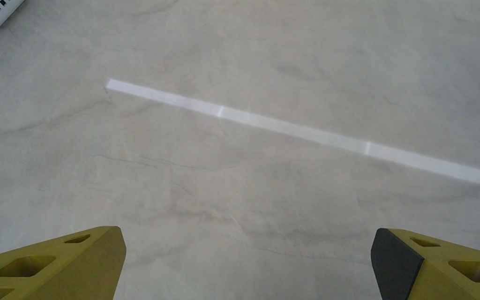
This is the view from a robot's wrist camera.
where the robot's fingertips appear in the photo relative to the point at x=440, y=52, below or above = below
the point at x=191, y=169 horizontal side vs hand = left
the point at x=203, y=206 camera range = 23 cm
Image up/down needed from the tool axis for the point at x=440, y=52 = up
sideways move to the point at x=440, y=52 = 17 cm to the right
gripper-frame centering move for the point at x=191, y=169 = 5 cm to the left / 6 cm down
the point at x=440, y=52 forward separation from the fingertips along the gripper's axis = 20 cm
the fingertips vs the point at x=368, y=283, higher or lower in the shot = higher
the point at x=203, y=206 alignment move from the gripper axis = 4 cm to the left / 8 cm down
